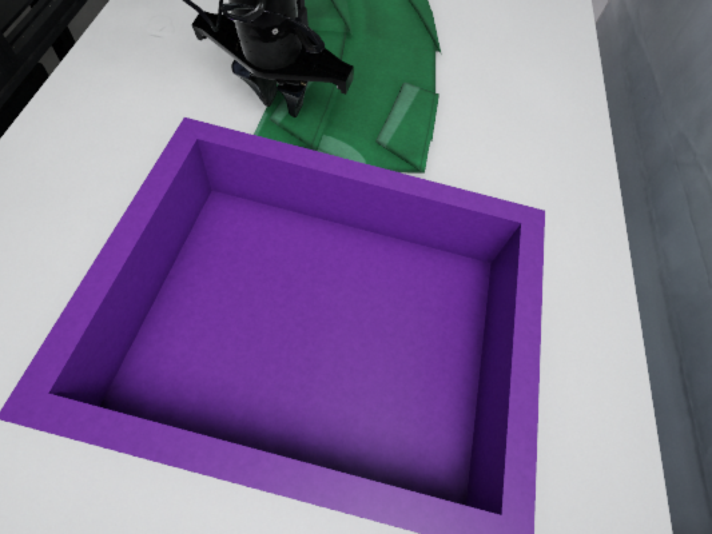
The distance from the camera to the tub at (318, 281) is 437 millimetres.
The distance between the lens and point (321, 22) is 614 millimetres.
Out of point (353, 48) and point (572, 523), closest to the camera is point (572, 523).
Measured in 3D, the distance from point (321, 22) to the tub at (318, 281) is 392 millimetres.
